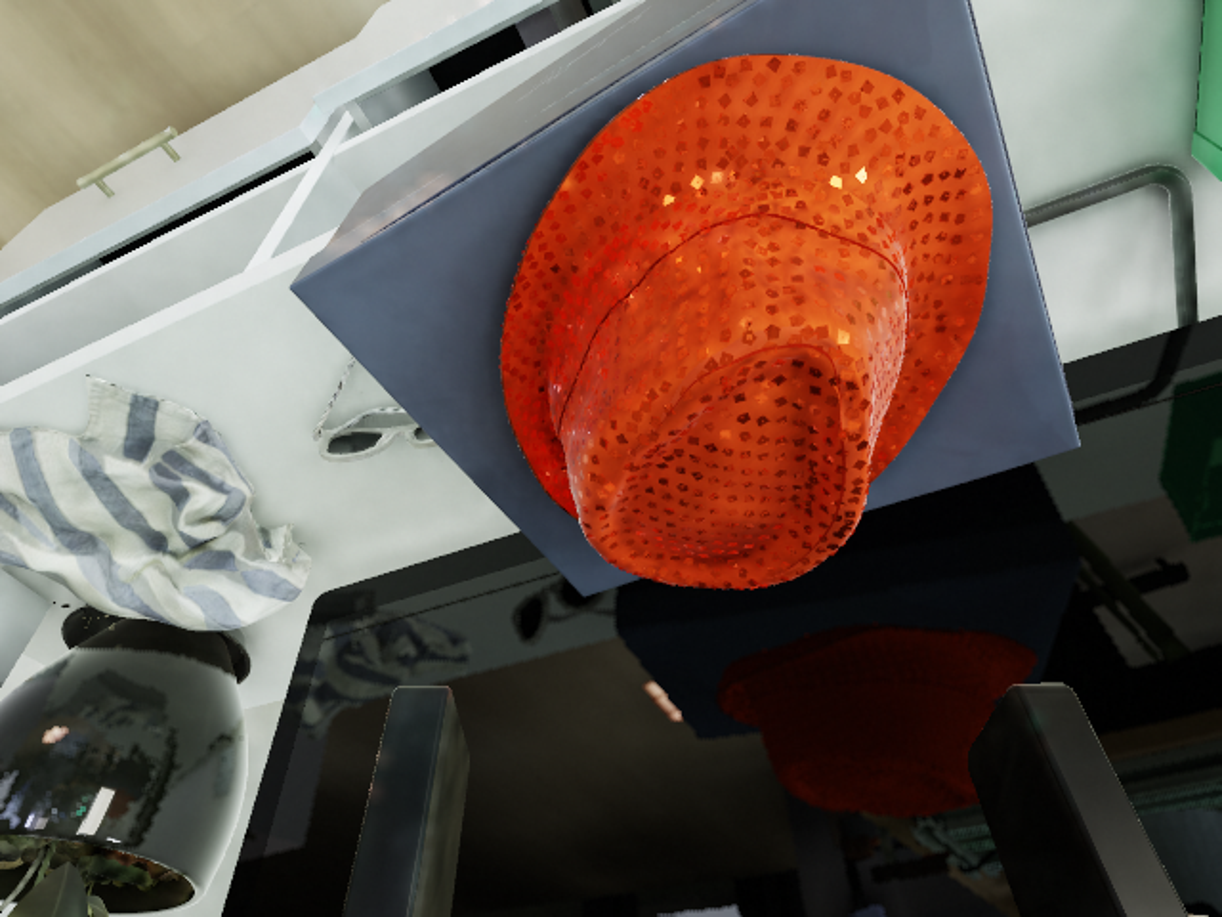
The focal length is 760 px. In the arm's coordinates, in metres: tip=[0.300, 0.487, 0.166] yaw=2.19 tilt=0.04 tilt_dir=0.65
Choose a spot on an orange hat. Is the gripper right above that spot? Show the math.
Orange hat: at (820, 276)
Going straight down, the gripper lands at: (651, 68)
Offset right in the picture ≈ 0.059 m
Offset up in the picture ≈ -0.045 m
Picture right, in the arm's axes = (cos(yaw), sin(yaw)) = (cos(2.19), sin(2.19)) = (-0.580, 0.814)
Picture up, in the arm's axes = (-sin(yaw), cos(yaw)) = (-0.814, -0.580)
Move = offset right × picture right + offset up × picture up = 0.059 × (-0.580, 0.814) + (-0.045) × (-0.814, -0.580) = (0.002, 0.074) m
Goal = tip + move = (0.300, 0.487) + (0.002, 0.074) = (0.302, 0.561) m
Distance to move = √(0.002² + 0.074²) = 0.074 m
Lined up (within 0.02 m)? 0.074 ≥ 0.02, so no
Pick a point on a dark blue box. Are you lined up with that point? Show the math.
Dark blue box: at (463, 159)
Going straight down, the gripper lands at: (651, 68)
Offset right in the picture ≈ -0.084 m
Offset up in the picture ≈ -0.052 m
Picture right, in the arm's axes = (cos(yaw), sin(yaw)) = (cos(2.19), sin(2.19)) = (-0.580, 0.814)
Picture up, in the arm's axes = (-sin(yaw), cos(yaw)) = (-0.814, -0.580)
Move = offset right × picture right + offset up × picture up = -0.084 × (-0.580, 0.814) + (-0.052) × (-0.814, -0.580) = (0.091, -0.038) m
Goal = tip + move = (0.300, 0.487) + (0.091, -0.038) = (0.391, 0.449) m
Distance to move = √(0.091² + (-0.038)²) = 0.099 m
Lined up (within 0.02 m)? 0.099 ≥ 0.02, so no
